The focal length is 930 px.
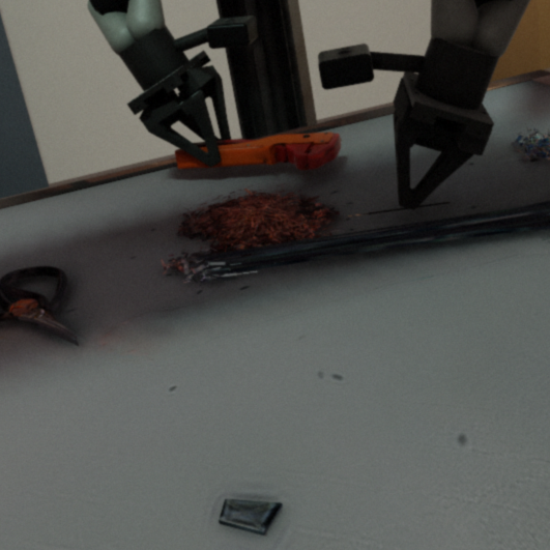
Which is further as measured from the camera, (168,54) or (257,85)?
(257,85)

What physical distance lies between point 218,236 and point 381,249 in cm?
16.7

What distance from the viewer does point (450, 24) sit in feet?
2.345

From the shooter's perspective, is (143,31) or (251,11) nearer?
(143,31)

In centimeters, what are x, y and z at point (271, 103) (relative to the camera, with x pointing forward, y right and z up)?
(135.4, -0.5, 25.1)

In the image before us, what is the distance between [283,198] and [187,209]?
0.310ft

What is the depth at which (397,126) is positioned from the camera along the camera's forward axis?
75.1 cm

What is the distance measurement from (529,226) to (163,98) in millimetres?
422

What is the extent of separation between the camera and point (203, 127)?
94.5 cm

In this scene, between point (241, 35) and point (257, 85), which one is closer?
point (241, 35)

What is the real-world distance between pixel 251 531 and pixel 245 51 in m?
0.986

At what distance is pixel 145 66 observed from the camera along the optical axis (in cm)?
93.5

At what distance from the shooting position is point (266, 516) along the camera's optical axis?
46.6 cm

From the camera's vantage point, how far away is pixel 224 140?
1.000 meters

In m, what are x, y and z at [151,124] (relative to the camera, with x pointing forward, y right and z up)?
(0.944, -0.125, 0.152)

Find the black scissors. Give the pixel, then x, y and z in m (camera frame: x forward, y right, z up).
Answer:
(31, 300), at (0.741, -0.193, -0.020)

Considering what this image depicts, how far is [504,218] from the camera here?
729 millimetres

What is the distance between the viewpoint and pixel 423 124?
29.28 inches
